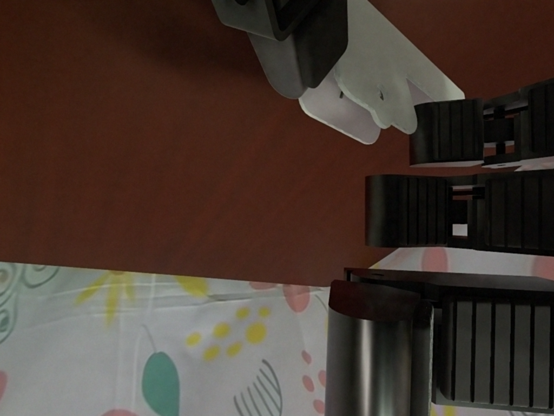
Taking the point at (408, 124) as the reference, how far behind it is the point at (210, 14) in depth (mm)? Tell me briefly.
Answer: by 59 mm
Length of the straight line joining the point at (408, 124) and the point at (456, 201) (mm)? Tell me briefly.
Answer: About 32 mm apart.
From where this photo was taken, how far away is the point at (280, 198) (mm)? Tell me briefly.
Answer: Its depth is about 312 mm.
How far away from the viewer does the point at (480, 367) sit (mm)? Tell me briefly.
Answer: 60 mm from the camera.
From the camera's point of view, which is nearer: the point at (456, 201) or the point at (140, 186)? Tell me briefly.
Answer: That's the point at (456, 201).
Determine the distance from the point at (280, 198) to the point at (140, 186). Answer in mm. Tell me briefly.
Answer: Roughly 131 mm in a straight line.
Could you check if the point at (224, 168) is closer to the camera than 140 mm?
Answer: No.
